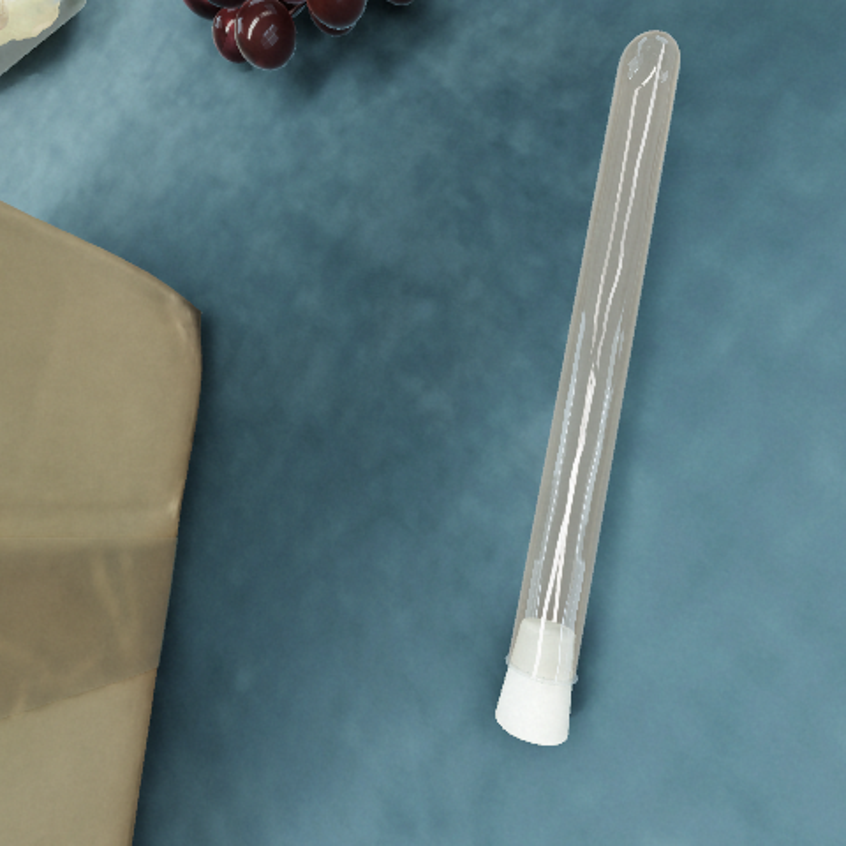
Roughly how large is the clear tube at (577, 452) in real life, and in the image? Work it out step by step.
Real size ≈ 18.6 cm
Edges: (539, 681), (648, 31)
Size in pixels = √((648 − 539)² + (681 − 31)²) = 659 px
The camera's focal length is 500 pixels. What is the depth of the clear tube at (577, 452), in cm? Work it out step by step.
Depth = focal length × real size ÷ size in pixels = 500 × 18.6 ÷ 659 = 14.1 cm
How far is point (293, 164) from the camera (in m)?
0.196
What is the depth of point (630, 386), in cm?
15.4
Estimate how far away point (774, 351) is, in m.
0.146
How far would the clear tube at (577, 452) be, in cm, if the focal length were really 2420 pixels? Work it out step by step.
Depth = focal length × real size ÷ size in pixels = 2420 × 18.6 ÷ 659 = 68.3 cm
